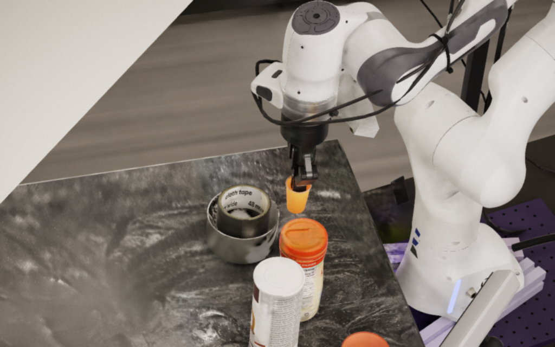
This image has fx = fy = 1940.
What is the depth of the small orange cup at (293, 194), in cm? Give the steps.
Actual size ≈ 3.5 cm
Opposite edges: (286, 192), (307, 199)
Size in pixels = √((307 - 286)² + (199 - 192)²) = 22 px
Depth = focal length · actual size / size in pixels = 1940 · 3.5 / 22 = 308.6 cm
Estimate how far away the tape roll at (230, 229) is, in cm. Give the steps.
Actual size ≈ 8.6 cm
Opposite edges: (217, 209), (270, 213)
Size in pixels = √((270 - 217)² + (213 - 209)²) = 53 px
Depth = focal length · actual size / size in pixels = 1940 · 8.6 / 53 = 314.8 cm
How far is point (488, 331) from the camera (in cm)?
242.8
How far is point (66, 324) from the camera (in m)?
3.06
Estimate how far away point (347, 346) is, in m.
2.98
